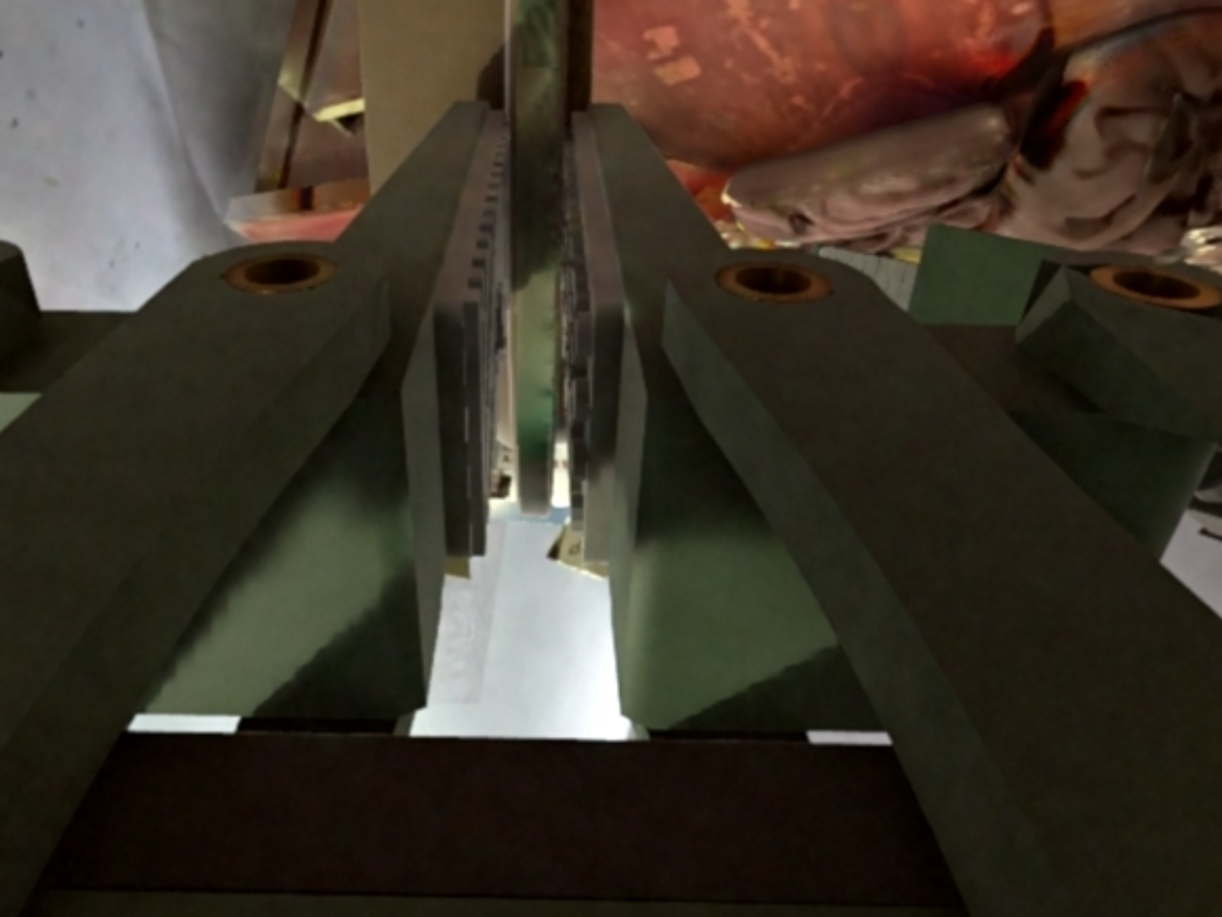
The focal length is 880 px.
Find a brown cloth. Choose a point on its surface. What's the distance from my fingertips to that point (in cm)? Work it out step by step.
Where the fingertips would meet: at (537, 196), depth ≈ 11.8 cm
Brown cloth: at (797, 199), depth ≈ 48.6 cm
Forward = object depth − fingertip depth = 48.6 − 11.8 = 36.8 cm
Right of the fingertips ≈ 14.7 cm
Down from the fingertips ≈ -10.7 cm
Distance = √(forward² + right² + down²) = √(36.8² + 14.7² + (-10.7)²) = 41.0 cm
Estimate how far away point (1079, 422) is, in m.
0.04
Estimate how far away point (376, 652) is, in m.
0.05
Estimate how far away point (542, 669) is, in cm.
130.3
